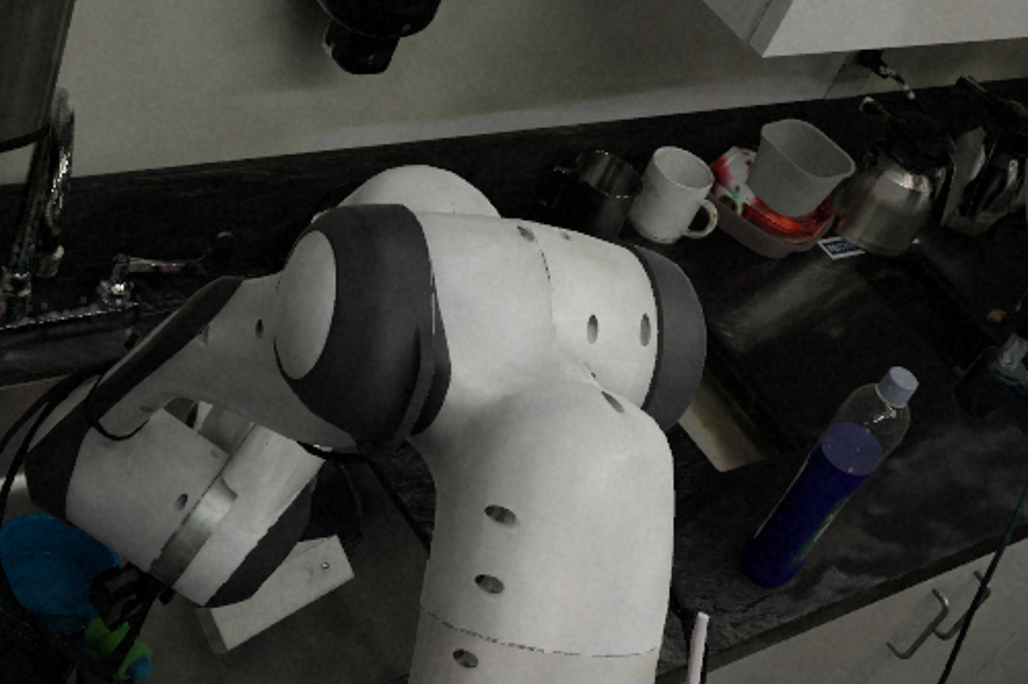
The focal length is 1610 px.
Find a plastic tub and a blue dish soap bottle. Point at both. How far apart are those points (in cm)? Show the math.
Plastic tub: at (818, 167), depth ≈ 200.8 cm
Blue dish soap bottle: at (775, 546), depth ≈ 151.4 cm
Difference across the image ≈ 44.4 cm
Depth difference = 200.8 − 151.4 = 49.4 cm
Total distance = √(difference across the image² + depth difference²) = √(44.4² + 49.4²) = 66.4 cm
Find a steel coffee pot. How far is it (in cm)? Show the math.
Position in the image: (917, 188)
Opposite edges: (870, 253), (917, 113)
Apparent span = √((917 − 870)² + (253 − 113)²) = 148 px
Real span ≈ 18.6 cm
Depth = focal length × real span / apparent span = 1610 × 18.6 / 148 = 202.3 cm
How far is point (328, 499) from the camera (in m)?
1.547
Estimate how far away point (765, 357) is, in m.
1.842
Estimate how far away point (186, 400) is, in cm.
157.7
